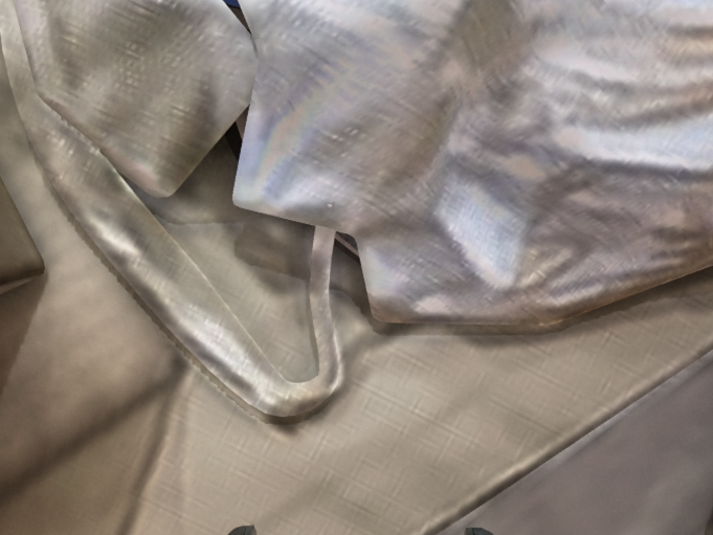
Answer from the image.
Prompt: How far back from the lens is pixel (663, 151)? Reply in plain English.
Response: Pixel (663, 151) has a depth from the camera of 11.8 cm.

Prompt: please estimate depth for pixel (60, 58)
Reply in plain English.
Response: The scene depth at pixel (60, 58) is 13.1 cm.

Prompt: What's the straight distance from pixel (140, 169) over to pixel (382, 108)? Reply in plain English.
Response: The Euclidean distance from pixel (140, 169) to pixel (382, 108) measures 6.4 cm.

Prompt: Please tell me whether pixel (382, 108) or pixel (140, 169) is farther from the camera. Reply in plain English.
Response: Comparing pixel (140, 169) and pixel (382, 108), the more distant object is pixel (140, 169).

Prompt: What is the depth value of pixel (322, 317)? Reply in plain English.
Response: Pixel (322, 317) is at a depth of 14.7 cm.

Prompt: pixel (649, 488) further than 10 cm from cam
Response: Yes.

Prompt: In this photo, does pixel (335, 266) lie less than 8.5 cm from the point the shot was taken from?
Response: No.

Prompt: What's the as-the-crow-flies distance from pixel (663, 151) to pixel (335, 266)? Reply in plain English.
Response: The estimated distance from pixel (335, 266) to pixel (663, 151) is 8.1 cm.

